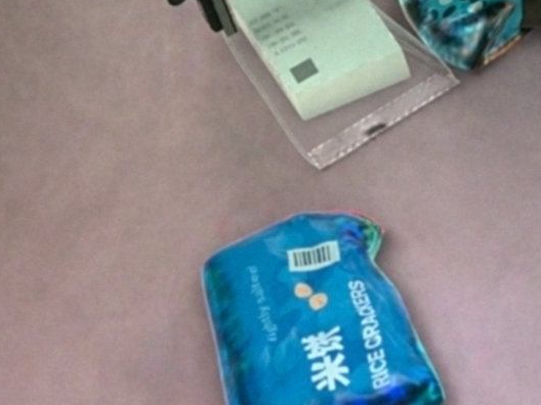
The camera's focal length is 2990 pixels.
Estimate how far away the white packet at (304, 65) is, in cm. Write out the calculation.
True size ≈ 8.9 cm
Endpoints: (261, 95), (383, 13)
Size in pixels = √((383 − 261)² + (95 − 13)²) = 147 px
Depth = focal length × true size / size in pixels = 2990 × 8.9 / 147 = 181.0 cm
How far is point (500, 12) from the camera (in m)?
1.725
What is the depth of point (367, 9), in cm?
177.4
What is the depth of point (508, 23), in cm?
174.4
